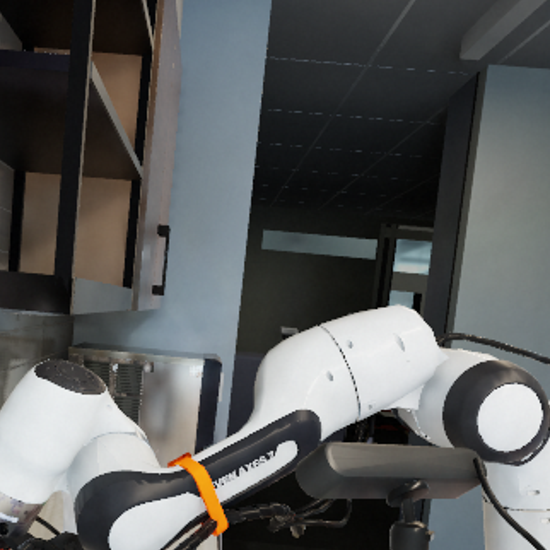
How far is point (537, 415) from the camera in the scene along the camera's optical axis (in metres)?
0.892

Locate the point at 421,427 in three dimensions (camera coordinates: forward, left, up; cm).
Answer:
(96.8, -15.8, -16.9)

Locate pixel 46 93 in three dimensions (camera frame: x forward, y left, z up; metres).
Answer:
(1.328, 0.342, 0.268)

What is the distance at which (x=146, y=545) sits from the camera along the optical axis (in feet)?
2.542

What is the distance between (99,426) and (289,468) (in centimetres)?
19.2

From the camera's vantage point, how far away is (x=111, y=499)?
0.761m

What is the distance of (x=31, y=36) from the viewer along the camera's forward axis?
2.136 metres

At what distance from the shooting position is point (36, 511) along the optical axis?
82.9 centimetres

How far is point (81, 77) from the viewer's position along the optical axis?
119.5 cm

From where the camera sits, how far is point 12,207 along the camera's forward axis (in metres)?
2.185

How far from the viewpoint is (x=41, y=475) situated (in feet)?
2.652

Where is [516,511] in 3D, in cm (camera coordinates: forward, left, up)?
(97.1, -26.4, -26.1)

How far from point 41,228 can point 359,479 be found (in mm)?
1783

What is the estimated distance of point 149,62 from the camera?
2.225m
